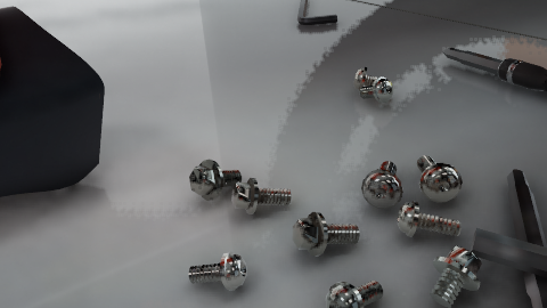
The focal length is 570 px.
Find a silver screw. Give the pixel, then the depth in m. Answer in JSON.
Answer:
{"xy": [242, 194], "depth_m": 0.182}

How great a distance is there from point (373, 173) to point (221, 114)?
10.0 centimetres

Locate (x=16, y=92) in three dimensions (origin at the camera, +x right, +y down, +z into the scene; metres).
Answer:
(-0.078, -0.018, 0.169)

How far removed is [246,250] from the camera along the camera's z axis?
6.77 inches

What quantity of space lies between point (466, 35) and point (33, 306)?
0.904 ft

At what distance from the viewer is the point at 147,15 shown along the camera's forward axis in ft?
1.478

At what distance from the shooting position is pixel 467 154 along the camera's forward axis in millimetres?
213

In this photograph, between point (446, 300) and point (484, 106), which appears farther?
point (484, 106)

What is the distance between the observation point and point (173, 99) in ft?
0.930

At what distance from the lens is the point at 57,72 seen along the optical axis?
0.573ft

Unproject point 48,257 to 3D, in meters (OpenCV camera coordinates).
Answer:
(-0.070, 0.032, 0.176)

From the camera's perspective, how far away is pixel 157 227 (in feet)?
0.609

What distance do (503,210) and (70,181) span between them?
14.9 cm

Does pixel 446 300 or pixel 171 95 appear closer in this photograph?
pixel 446 300

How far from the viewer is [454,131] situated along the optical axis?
230 mm

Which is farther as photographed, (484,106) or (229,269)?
(484,106)

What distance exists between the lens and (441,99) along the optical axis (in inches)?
10.16

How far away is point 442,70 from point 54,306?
0.703 ft
